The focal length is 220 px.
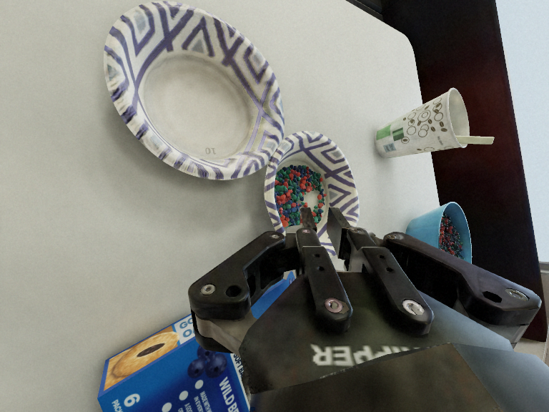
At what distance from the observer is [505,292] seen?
8.1 cm

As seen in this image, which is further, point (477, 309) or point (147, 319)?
point (147, 319)

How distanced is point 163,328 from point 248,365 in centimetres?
15.5

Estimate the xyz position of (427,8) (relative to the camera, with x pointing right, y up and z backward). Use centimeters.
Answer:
(61.5, 79.3, -86.7)

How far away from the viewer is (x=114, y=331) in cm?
16.2

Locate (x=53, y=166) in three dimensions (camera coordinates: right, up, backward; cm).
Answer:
(-15.4, 2.8, -15.0)

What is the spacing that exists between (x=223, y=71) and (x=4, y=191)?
0.647 ft

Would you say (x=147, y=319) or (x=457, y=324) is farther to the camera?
(x=147, y=319)

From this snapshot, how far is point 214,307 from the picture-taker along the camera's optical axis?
77 mm

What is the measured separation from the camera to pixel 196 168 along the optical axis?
172mm

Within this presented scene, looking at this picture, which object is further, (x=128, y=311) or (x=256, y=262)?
(x=128, y=311)

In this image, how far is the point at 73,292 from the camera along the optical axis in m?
0.151

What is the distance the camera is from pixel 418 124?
32.3 cm

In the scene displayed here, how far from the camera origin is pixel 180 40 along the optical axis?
0.626 ft

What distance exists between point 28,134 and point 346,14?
462 mm

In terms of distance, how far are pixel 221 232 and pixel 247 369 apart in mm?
162

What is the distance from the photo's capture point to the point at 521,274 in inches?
31.99

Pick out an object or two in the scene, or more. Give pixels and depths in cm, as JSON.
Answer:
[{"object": "paper cup", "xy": [430, 127], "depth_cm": 31.1}, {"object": "empty patterned paper bowl", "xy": [182, 71], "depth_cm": 20.5}, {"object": "blue bowl", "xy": [426, 232], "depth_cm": 38.0}, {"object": "spoon", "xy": [490, 140], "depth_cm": 30.5}]
